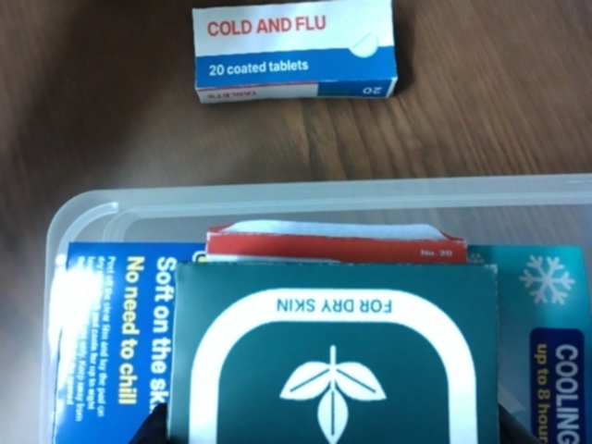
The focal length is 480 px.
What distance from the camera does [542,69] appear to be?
30.3cm

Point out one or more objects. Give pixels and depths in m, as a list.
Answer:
- white box (345, 50): 0.275 m

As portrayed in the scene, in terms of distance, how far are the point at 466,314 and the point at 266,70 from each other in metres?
0.220

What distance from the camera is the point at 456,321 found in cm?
8.7

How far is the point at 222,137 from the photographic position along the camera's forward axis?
29.8 centimetres

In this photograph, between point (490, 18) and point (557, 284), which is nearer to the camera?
point (557, 284)

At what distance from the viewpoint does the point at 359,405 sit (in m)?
0.085

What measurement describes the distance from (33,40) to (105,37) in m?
0.047

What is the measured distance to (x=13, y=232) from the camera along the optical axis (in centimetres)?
29.1

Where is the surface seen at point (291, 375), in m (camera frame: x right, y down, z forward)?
(-0.001, 0.028, 0.086)

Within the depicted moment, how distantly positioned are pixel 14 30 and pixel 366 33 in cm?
22.7

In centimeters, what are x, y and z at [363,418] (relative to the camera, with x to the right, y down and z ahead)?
(1.2, 3.5, 8.4)

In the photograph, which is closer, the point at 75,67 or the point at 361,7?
the point at 361,7

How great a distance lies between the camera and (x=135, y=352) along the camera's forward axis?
0.154m

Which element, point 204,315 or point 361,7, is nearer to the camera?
point 204,315

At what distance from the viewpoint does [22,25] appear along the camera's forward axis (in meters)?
0.310

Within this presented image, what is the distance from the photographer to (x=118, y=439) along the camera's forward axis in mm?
152

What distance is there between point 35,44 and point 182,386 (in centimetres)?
30.3
